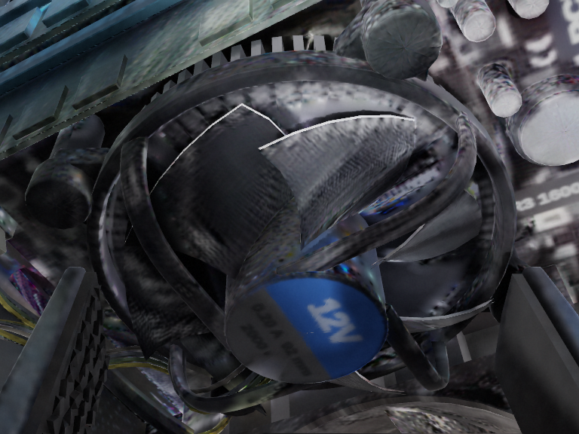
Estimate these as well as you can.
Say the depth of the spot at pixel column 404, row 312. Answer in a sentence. It's about 0.179 m away.
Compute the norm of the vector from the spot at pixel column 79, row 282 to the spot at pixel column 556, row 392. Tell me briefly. Looks like 0.088 m.
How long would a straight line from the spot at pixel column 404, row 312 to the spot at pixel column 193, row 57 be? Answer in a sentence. It's about 0.088 m.
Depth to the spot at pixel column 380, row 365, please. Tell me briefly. About 0.185 m from the camera.
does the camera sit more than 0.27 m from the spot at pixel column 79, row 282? no
